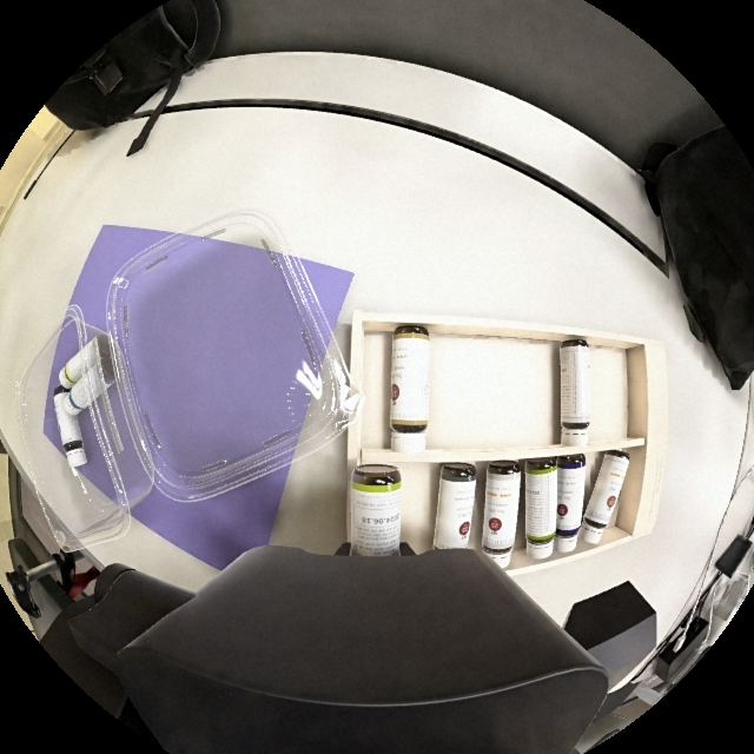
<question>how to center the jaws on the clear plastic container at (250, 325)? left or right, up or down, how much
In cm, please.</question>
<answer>Roughly 7.4 centimetres left and 11.4 centimetres up.</answer>
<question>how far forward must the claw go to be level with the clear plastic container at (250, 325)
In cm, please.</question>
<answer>4.9 centimetres forward.</answer>
